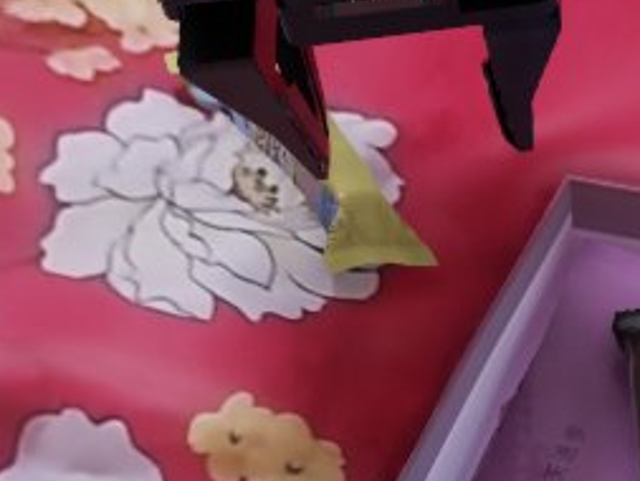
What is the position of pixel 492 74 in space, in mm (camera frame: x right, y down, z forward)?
(46, -44, 1049)

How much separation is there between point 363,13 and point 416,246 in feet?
0.46

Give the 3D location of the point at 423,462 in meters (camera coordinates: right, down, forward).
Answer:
(0.028, 0.059, 1.056)

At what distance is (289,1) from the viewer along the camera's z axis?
3.308 ft

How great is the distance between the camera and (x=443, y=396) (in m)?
1.07

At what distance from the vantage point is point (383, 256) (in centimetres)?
112.9

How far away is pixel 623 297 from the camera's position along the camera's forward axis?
1126mm

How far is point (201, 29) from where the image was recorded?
103.4 cm

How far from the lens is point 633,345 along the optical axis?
1.09 metres

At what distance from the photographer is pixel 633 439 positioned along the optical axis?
1.09 m

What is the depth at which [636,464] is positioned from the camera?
108.2cm

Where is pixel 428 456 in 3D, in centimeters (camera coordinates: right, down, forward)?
(2.9, 5.8, 105.9)

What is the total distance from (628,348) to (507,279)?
3.9cm

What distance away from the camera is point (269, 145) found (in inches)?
45.81

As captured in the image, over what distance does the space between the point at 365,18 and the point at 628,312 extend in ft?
0.47
